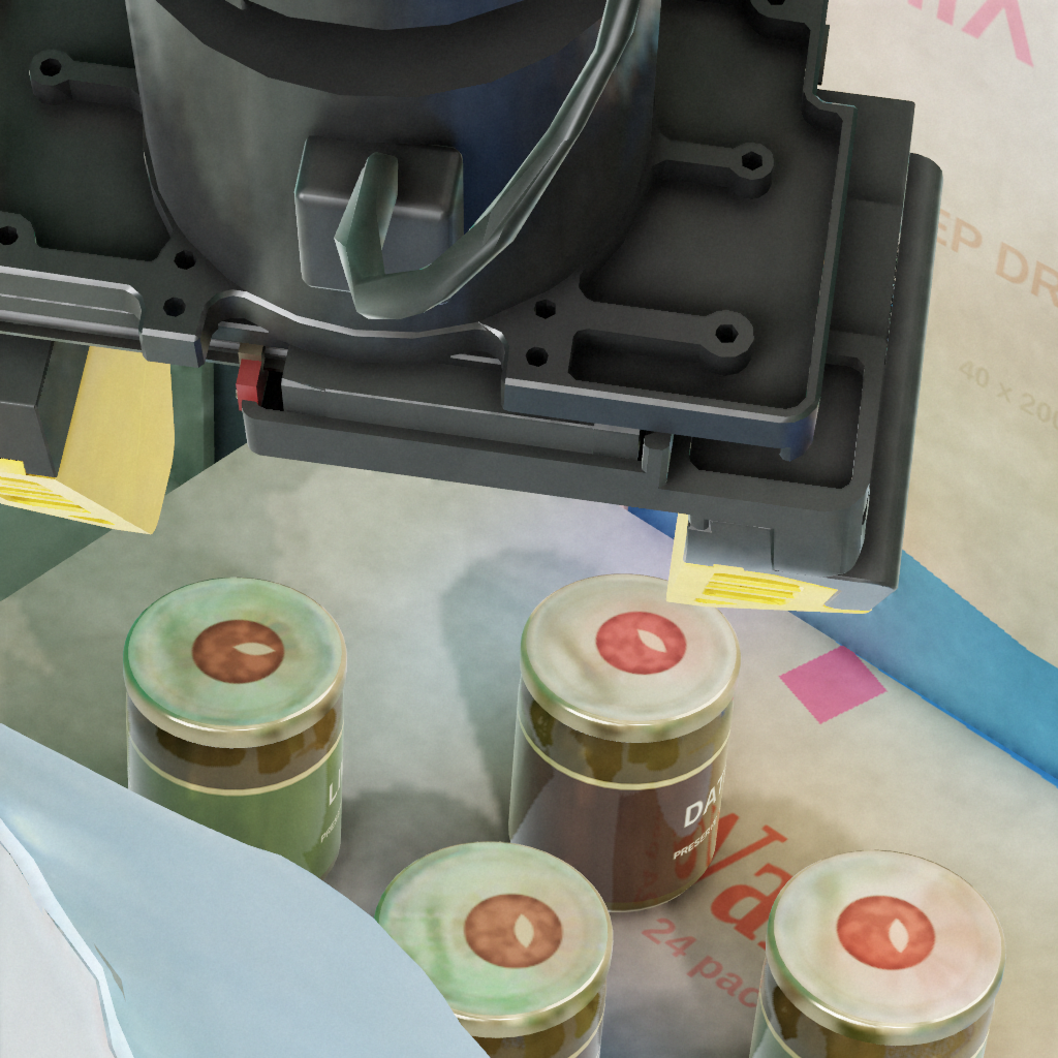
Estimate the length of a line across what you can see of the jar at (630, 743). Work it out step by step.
Physical size ≈ 4.7 cm
Edges: (515, 732), (727, 753)
Size in the image = sqrt((727 - 515)^2 + (753 - 732)^2) = 213 px
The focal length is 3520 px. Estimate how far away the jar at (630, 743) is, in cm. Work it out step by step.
Depth = focal length * physical size / size in the image = 3520 * 4.7 / 213 = 77.7 cm
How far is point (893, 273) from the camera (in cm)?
41.0
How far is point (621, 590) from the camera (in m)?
0.789
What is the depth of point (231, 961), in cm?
52.6
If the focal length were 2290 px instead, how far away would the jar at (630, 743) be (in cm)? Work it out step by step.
Depth = focal length * physical size / size in the image = 2290 * 4.7 / 213 = 50.5 cm
